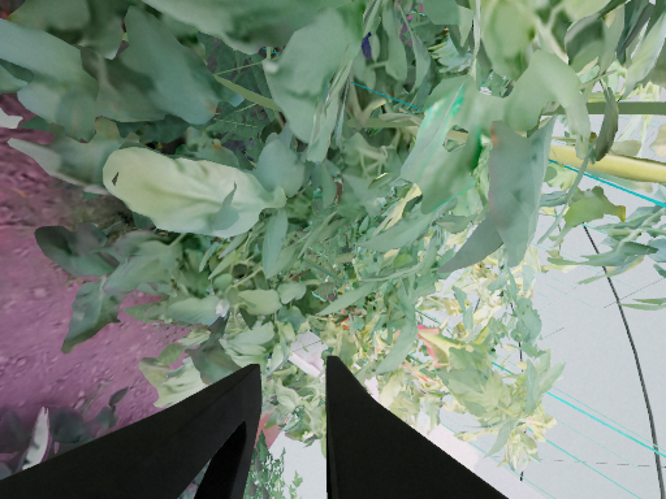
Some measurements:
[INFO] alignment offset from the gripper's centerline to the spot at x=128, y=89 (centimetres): left 21.8, up 16.2
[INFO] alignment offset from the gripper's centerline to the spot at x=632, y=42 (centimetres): right 23.4, up 16.0
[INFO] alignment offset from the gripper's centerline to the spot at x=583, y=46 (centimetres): right 18.4, up 15.0
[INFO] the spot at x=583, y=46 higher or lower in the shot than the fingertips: higher
